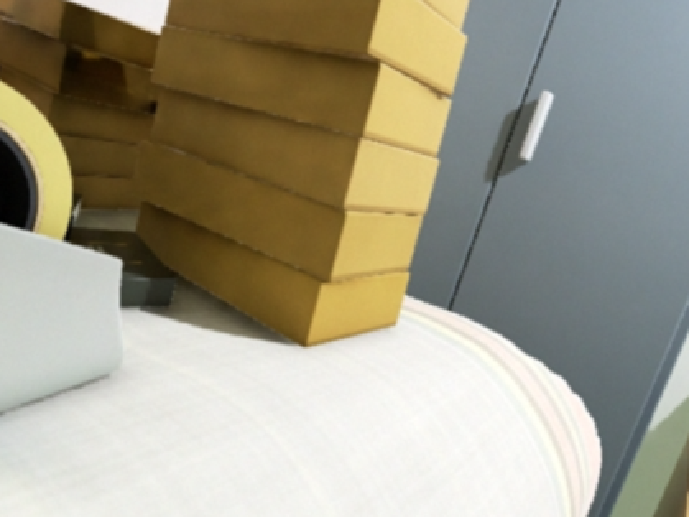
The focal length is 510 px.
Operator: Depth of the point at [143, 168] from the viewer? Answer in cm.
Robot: About 42.5cm from the camera.
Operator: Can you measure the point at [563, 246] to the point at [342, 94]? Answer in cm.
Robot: roughly 84.6cm
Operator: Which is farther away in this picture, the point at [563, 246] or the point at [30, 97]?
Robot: The point at [563, 246] is the more distant one.
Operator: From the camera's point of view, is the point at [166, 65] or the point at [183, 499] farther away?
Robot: The point at [166, 65].
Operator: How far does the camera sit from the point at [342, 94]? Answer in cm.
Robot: I'd say 30.7cm.
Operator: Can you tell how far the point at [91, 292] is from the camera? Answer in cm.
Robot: 24.4cm from the camera.
